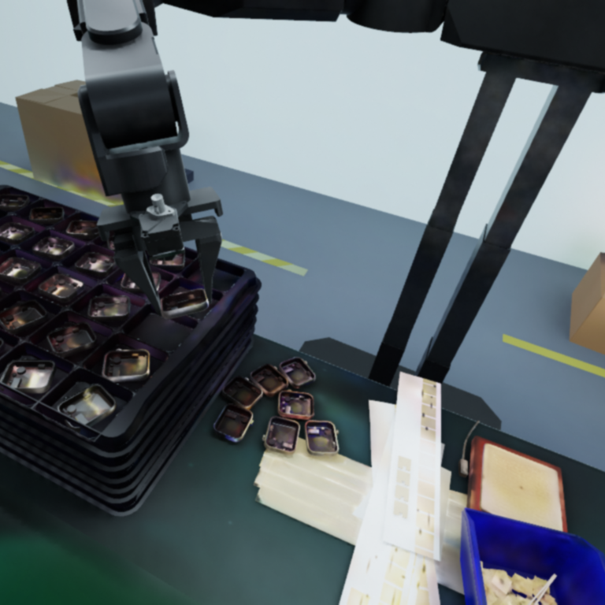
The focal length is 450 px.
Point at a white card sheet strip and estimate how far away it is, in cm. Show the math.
Position in the image: (410, 442)
Edge pixels: (390, 465), (440, 466)
Apparent span = √((440 − 390)² + (466 − 465)²) = 50 px
True span ≈ 5.9 cm
Depth = focal length × true span ÷ apparent span = 450 × 5.9 ÷ 50 = 53.1 cm
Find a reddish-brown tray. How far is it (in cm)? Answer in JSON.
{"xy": [476, 459], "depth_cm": 52.7}
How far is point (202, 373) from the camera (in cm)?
51.7
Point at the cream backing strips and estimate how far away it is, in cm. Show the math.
Position in the image: (287, 490)
Edge pixels: (260, 463), (359, 504)
Apparent span = √((359 − 260)² + (504 − 463)²) = 107 px
True span ≈ 11.4 cm
Depth = focal length × true span ÷ apparent span = 450 × 11.4 ÷ 107 = 47.9 cm
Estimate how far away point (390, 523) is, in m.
0.465
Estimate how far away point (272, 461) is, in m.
0.514
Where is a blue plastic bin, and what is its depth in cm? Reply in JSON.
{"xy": [588, 577], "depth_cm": 40.4}
